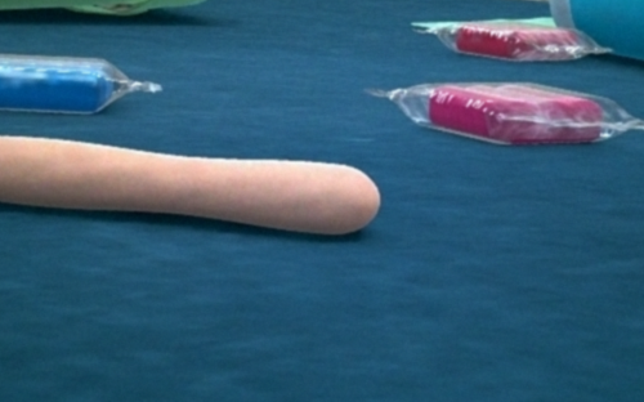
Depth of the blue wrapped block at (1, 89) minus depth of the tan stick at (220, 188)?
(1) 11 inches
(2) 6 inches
2
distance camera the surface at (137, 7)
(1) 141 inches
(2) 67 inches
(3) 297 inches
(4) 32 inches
4
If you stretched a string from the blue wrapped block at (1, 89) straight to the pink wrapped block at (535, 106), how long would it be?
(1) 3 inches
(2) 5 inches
2
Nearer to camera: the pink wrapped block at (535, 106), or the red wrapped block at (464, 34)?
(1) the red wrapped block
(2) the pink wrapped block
2
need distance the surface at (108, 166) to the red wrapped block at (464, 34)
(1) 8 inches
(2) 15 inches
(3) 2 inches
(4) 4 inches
2
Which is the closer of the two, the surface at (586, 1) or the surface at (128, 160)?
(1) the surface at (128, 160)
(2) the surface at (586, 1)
1
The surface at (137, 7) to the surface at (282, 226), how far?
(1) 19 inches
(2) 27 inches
1
